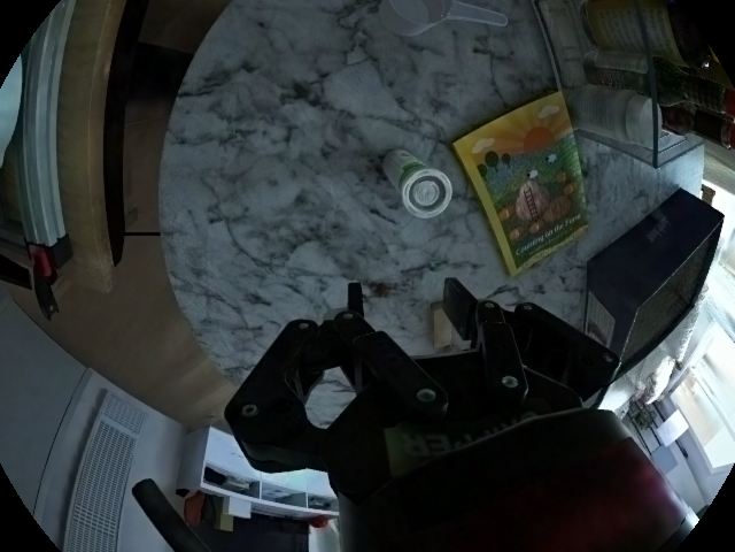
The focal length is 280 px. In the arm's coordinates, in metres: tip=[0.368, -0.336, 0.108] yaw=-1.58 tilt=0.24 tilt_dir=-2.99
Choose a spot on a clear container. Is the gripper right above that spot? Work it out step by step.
Clear container: at (594, 75)
Where the gripper would land: (373, 213)
Gap right in the picture ~ 0.186 m
Gap up in the picture ~ 0.164 m
Picture right, in the arm's axes = (cos(yaw), sin(yaw)) = (cos(-1.58), sin(-1.58)) = (-0.009, -1.000)
Picture up, in the arm's axes = (-sin(yaw), cos(yaw)) = (1.000, -0.009)
Move = gap right * picture right + gap up * picture up = 0.186 * (-0.009, -1.000) + 0.164 * (1.000, -0.009) = (0.162, -0.187) m
New position = tip + move = (0.368, -0.336) + (0.162, -0.187) = (0.530, -0.523) m
Distance to move = sqrt(0.162**2 + (-0.187)**2) = 0.247 m
Lined up (within 0.02 m)? 0.247 >= 0.02, so no
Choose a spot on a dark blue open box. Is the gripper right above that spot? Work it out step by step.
Dark blue open box: at (618, 308)
Where the gripper would land: (373, 213)
Gap right in the picture ~ 0.346 m
Gap up in the picture ~ -0.104 m
Picture right, in the arm's axes = (cos(yaw), sin(yaw)) = (cos(-1.58), sin(-1.58)) = (-0.009, -1.000)
Picture up, in the arm's axes = (-sin(yaw), cos(yaw)) = (1.000, -0.009)
Move = gap right * picture right + gap up * picture up = 0.346 * (-0.009, -1.000) + (-0.104) * (1.000, -0.009) = (-0.107, -0.345) m
New position = tip + move = (0.368, -0.336) + (-0.107, -0.345) = (0.261, -0.681) m
Distance to move = sqrt((-0.107)**2 + (-0.345)**2) = 0.361 m
Lined up (within 0.02 m)? 0.361 >= 0.02, so no
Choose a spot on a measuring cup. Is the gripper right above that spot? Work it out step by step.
Measuring cup: at (424, 16)
Where the gripper would land: (373, 213)
Gap right in the picture ~ 0.043 m
Gap up in the picture ~ 0.188 m
Picture right, in the arm's axes = (cos(yaw), sin(yaw)) = (cos(-1.58), sin(-1.58)) = (-0.009, -1.000)
Picture up, in the arm's axes = (-sin(yaw), cos(yaw)) = (1.000, -0.009)
Move = gap right * picture right + gap up * picture up = 0.043 * (-0.009, -1.000) + 0.188 * (1.000, -0.009) = (0.188, -0.045) m
New position = tip + move = (0.368, -0.336) + (0.188, -0.045) = (0.556, -0.381) m
Distance to move = sqrt(0.188**2 + (-0.045)**2) = 0.193 m
Lined up (within 0.02 m)? 0.193 >= 0.02, so no
